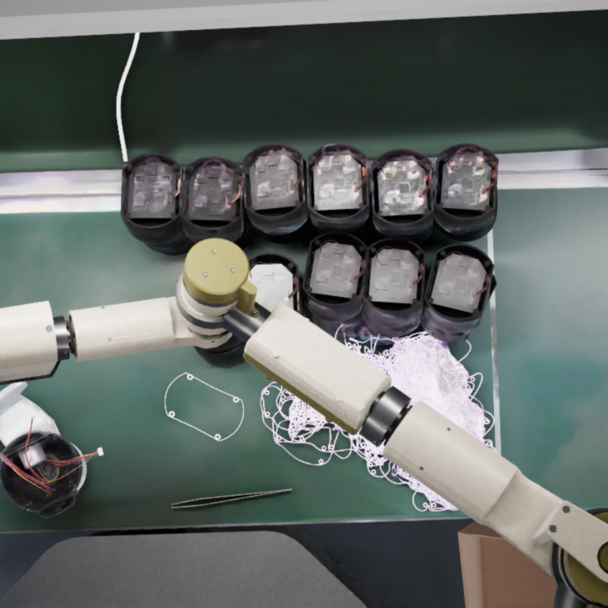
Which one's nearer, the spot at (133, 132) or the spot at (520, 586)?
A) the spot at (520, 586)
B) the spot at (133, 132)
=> B
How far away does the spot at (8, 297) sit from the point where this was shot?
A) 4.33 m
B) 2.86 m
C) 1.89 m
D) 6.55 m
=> C
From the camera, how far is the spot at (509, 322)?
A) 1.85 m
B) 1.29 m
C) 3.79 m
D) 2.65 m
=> A
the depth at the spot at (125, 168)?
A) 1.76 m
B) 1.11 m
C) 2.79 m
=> A
